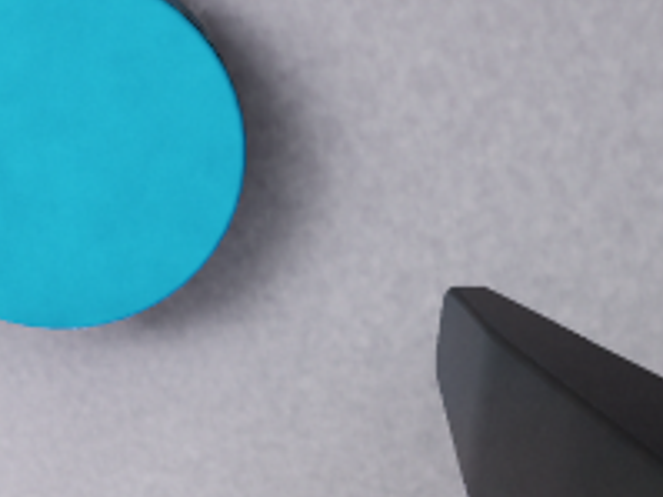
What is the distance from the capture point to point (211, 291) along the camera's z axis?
180 millimetres

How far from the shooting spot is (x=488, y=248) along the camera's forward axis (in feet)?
0.606

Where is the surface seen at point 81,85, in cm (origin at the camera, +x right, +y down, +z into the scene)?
(-3.4, -2.2, 14.9)

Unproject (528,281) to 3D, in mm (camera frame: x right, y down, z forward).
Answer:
(30, 5, 188)

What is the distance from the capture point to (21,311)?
15.9 centimetres

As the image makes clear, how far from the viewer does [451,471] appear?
19.9cm

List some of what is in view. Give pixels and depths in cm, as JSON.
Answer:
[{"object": "blue round disc", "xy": [54, 218], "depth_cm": 15.5}]

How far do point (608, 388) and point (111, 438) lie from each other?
0.111 metres

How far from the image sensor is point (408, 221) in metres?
0.181

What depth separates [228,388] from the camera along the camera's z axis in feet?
0.611

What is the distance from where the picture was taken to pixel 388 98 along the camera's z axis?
173 mm

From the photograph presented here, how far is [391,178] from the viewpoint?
17.8 cm
